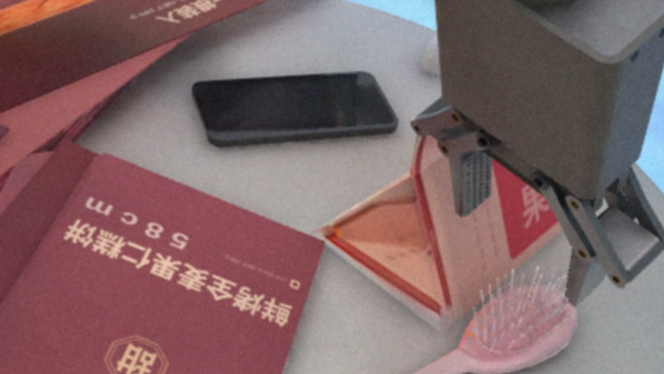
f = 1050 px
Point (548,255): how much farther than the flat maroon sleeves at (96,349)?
15.2 cm.

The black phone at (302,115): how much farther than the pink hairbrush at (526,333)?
13.8 cm.

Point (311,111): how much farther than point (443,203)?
14.3 cm.

